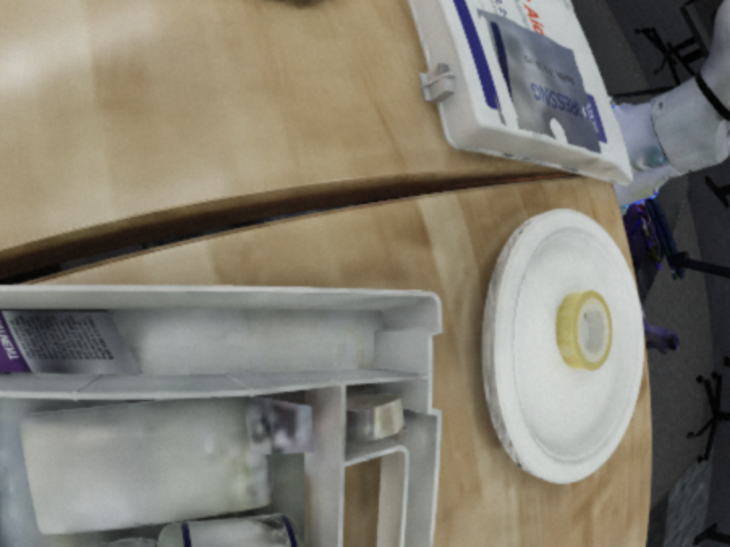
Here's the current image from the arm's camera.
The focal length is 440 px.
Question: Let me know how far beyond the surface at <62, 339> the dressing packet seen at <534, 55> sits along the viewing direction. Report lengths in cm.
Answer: ~11.1 cm

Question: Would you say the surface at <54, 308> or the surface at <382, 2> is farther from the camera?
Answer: The surface at <382, 2>

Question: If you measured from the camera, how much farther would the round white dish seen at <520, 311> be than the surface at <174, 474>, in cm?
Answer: ~8.8 cm

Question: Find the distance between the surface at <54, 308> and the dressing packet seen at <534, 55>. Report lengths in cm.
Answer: ~29.1 cm

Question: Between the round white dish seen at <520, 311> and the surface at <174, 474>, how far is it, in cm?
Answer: ~18.3 cm

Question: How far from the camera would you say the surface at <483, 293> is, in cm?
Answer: ~22.7 cm

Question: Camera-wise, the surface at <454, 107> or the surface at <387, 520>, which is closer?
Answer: The surface at <387, 520>

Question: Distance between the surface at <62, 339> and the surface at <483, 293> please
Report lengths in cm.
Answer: ~19.8 cm

